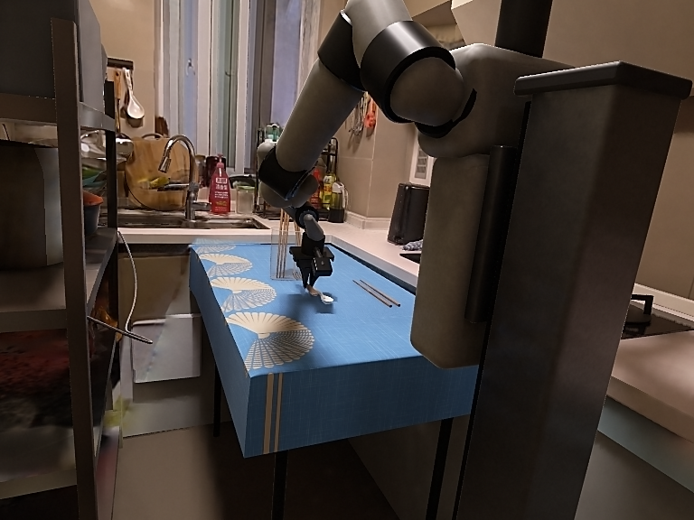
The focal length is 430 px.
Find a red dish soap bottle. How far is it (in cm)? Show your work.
Location: (222, 200)
Edge pixels: (219, 153), (219, 212)
Size in the image = 212 - 153 = 59 px
Real size ~ 26.9 cm
Depth = focal length * real size / size in the image = 430 * 26.9 / 59 = 196.1 cm
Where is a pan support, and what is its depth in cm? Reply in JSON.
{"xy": [635, 315], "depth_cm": 102.8}
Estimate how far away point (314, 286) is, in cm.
122.8
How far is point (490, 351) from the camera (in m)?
0.53
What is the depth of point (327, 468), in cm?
160.7
